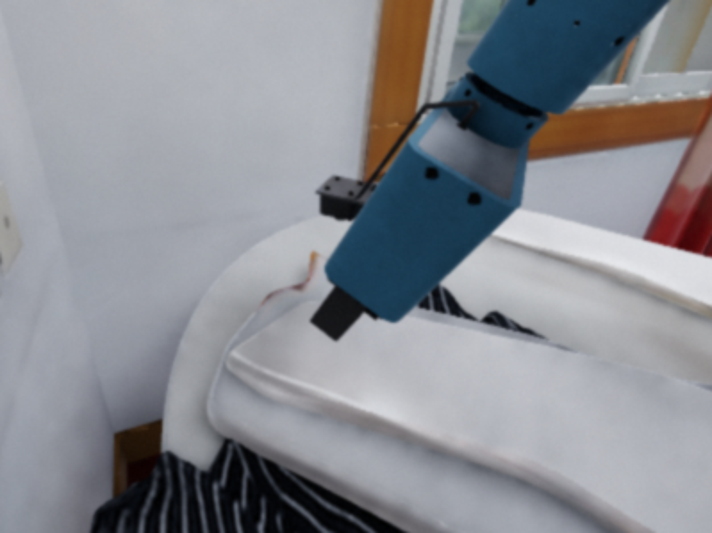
Of the point at (441,188) and the beige wall plate at (0,209), the camera is closer to the point at (441,188).
Between the point at (4,52) and the point at (88,514), the one that lies farther from the camera is the point at (88,514).
The point at (682,291) has a depth from the camera of 23.6 inches.
Of the point at (82,184) and the point at (554,207), the camera is farther from the point at (554,207).
